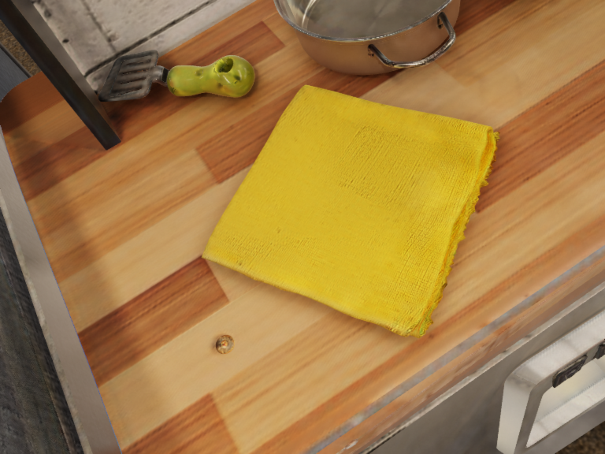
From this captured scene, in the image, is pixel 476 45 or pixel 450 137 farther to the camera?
pixel 476 45

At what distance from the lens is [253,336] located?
0.258m

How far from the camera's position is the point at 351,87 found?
31.7 centimetres

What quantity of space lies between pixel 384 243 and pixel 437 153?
0.050 metres

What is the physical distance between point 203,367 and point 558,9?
243 millimetres

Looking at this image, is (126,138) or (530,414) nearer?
(126,138)

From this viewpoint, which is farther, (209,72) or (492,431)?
(492,431)

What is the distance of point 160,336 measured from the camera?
26.8 cm

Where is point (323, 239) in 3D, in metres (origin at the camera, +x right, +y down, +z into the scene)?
(0.009, 0.005, 0.268)

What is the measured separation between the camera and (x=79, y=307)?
0.936 feet

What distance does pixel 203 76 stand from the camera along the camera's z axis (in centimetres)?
32.7

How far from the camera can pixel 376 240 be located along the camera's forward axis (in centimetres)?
26.2

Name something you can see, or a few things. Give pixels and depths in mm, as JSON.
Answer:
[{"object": "yellow cloth", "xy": [309, 220], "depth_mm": 275}]

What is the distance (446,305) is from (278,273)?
0.070m

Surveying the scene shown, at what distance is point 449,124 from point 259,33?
0.135 meters

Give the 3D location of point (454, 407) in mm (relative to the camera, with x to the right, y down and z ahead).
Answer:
(80, 95, 329)

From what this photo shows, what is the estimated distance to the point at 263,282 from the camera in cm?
26.5

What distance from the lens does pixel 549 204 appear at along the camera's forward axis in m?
0.257
